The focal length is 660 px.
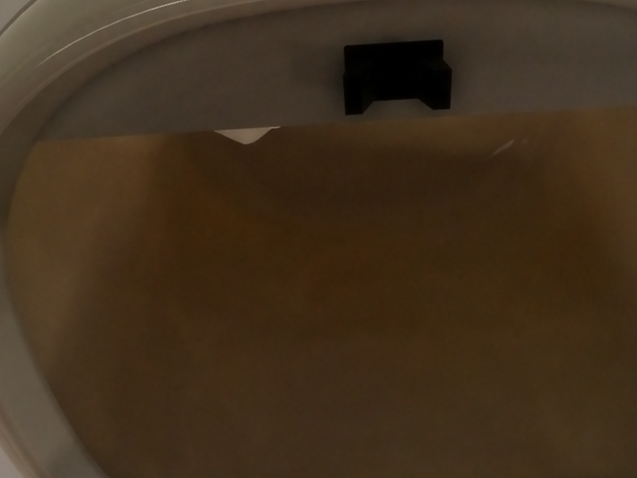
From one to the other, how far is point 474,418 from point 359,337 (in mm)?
43

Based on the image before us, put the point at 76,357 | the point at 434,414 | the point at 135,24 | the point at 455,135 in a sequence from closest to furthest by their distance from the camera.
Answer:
the point at 135,24
the point at 76,357
the point at 434,414
the point at 455,135

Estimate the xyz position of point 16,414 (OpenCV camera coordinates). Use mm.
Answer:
(-46, 27, 104)

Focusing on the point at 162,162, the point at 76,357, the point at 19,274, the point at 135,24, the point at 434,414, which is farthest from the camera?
the point at 162,162

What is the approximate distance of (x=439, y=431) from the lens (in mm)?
170

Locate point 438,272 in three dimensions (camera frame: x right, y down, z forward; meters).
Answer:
(0.039, 0.011, 0.215)

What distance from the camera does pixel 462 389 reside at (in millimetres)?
179

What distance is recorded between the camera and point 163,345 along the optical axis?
17.0 cm

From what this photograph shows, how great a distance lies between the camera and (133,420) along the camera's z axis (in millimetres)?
149

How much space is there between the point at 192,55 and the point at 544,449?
0.425ft

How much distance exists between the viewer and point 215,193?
0.224 metres

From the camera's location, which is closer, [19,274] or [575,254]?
[19,274]

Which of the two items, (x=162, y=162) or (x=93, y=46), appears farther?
(x=162, y=162)

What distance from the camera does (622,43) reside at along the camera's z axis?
7.0cm

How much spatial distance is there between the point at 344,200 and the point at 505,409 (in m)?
0.098

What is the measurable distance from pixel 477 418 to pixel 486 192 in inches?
3.44

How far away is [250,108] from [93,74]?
1.7cm

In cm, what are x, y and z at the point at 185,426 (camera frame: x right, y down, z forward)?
(-3.2, 4.5, 16.0)

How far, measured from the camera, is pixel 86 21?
0.206ft

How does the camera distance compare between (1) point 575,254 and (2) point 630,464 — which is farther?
(1) point 575,254

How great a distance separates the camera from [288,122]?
7.6 centimetres

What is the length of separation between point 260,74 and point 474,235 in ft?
0.525

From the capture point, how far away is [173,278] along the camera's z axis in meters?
0.185
